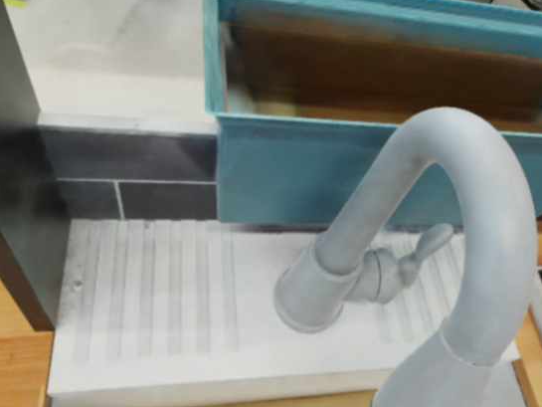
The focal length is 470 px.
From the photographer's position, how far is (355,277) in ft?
0.87

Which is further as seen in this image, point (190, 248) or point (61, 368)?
point (190, 248)

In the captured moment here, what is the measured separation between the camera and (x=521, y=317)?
0.13 meters

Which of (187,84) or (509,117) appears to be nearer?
(509,117)

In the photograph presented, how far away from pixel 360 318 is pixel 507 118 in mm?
175

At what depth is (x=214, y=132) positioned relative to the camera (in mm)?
273

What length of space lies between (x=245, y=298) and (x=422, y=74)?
0.19 metres

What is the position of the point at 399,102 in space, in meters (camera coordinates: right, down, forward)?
(0.085, -0.066, 0.304)

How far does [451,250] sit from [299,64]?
0.21m

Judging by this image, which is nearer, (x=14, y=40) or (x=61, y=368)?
(x=14, y=40)

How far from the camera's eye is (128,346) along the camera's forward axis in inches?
11.69

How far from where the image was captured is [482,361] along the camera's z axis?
137 mm

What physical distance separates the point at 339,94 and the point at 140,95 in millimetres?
959

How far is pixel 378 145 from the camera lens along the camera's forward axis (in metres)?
0.23

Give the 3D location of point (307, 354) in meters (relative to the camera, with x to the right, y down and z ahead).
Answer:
(0.026, 0.102, 0.312)

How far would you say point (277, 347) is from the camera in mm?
312

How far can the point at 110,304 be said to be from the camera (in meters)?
0.31

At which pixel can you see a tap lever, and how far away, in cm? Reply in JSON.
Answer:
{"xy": [400, 274], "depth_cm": 29.1}
